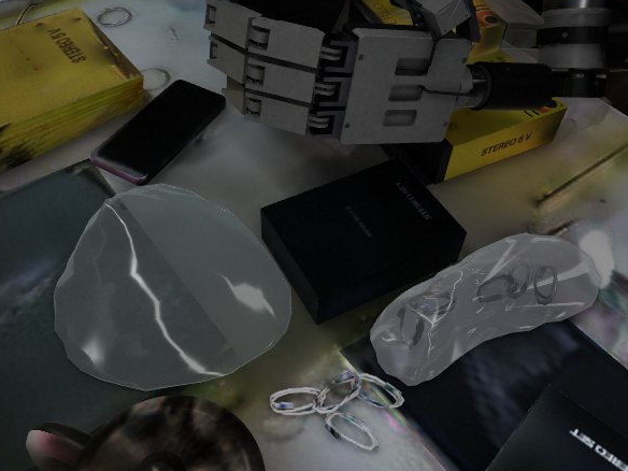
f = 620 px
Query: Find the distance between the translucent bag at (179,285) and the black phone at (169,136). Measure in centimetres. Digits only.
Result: 27.0
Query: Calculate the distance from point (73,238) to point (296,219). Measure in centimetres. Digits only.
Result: 22.4
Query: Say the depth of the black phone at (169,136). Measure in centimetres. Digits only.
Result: 74.7
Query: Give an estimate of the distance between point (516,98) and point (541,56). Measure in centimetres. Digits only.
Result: 7.5
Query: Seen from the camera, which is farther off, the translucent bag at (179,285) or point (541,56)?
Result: point (541,56)
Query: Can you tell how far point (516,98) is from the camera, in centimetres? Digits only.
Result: 60.3
